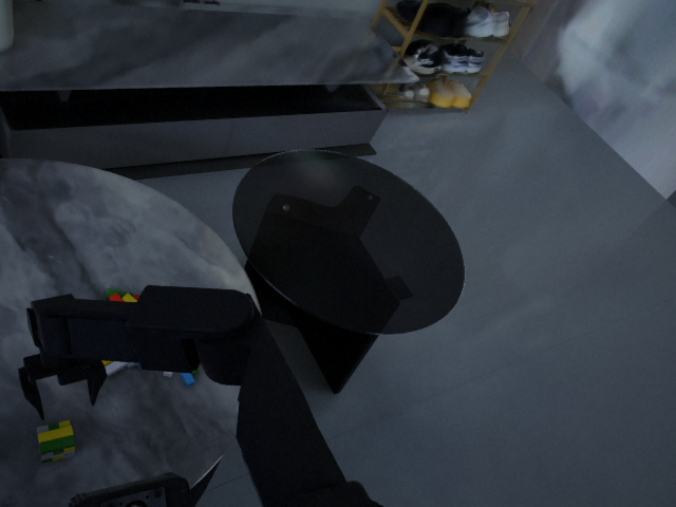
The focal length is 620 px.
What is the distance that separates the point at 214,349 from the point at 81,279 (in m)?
0.58

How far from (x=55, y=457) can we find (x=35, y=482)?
1.76 inches

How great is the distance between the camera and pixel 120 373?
45.75 inches

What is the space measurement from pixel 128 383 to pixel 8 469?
0.24 metres

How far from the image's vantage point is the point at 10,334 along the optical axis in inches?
44.78

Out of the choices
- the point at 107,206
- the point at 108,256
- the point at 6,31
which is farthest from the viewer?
the point at 6,31

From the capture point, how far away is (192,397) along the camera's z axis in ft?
3.87

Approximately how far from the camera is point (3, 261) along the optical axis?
4.046 feet

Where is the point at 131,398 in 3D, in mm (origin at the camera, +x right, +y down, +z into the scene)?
(-381, 268, 1136)

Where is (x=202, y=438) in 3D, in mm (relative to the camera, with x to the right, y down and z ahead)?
(-249, 341, 1132)

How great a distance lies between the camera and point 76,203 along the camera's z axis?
1.40 metres

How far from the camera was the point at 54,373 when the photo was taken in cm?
95.9

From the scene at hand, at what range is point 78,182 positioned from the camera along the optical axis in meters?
1.44

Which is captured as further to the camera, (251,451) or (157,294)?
(157,294)

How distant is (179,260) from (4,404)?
46.5cm

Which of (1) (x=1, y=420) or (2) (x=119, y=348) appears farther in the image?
(1) (x=1, y=420)

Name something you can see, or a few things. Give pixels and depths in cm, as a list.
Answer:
- green block (50,445): 99.4 cm

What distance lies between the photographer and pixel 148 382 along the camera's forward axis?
116.8cm
